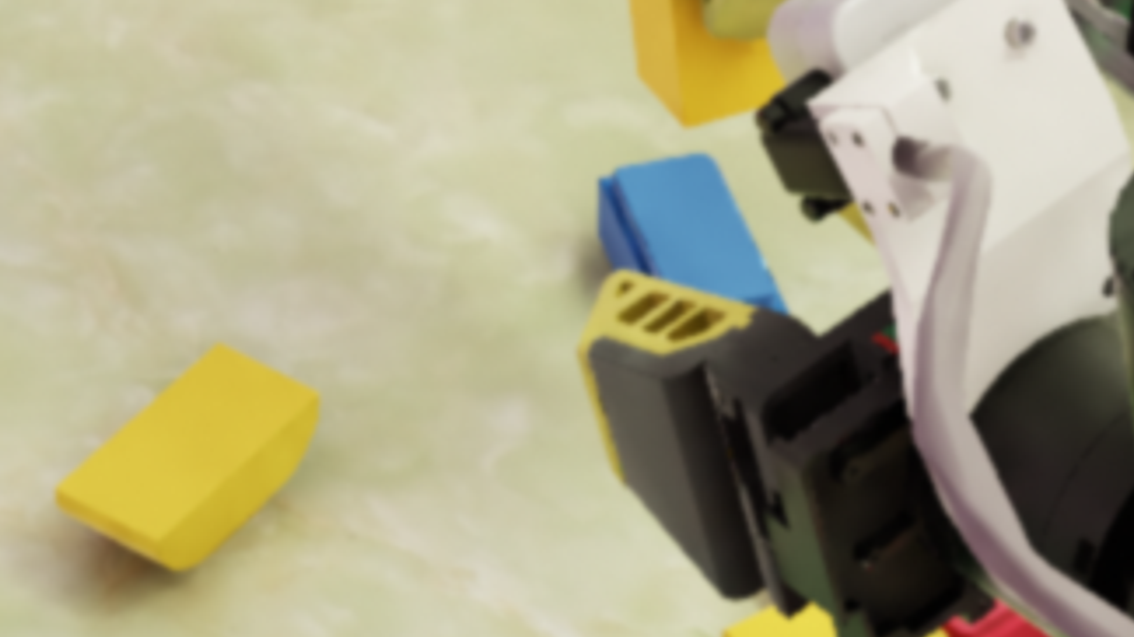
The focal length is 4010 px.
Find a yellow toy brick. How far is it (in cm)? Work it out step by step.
Position in the image: (260, 435)
Endpoints: (143, 406), (251, 514)
Size in the image = sqrt((251 - 143)^2 + (514 - 406)^2) = 153 px
Real size: about 3.7 cm
Distance = focal length * real size / size in the image = 4010 * 3.7 / 153 = 97.0 cm
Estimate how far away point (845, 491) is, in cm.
73.4
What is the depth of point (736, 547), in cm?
77.4
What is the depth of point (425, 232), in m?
1.058
